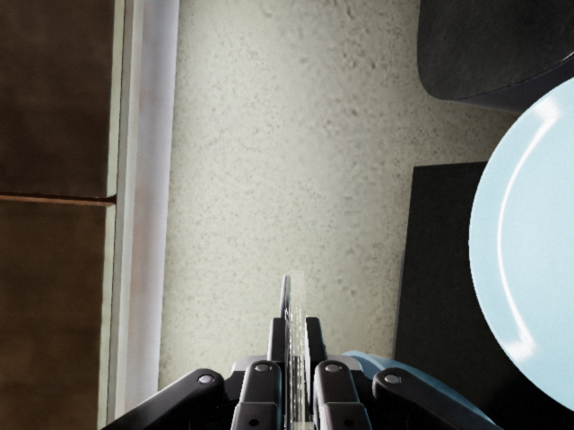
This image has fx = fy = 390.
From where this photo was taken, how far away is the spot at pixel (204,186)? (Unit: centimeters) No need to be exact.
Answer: 50 centimeters
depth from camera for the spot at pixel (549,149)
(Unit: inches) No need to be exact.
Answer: 12 inches
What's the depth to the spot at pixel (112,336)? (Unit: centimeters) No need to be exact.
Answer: 21 centimeters
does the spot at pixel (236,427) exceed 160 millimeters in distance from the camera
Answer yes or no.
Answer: no
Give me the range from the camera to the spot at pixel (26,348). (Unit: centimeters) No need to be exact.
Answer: 18 centimeters
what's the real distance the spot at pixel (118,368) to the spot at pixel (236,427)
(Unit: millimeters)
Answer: 355 millimeters
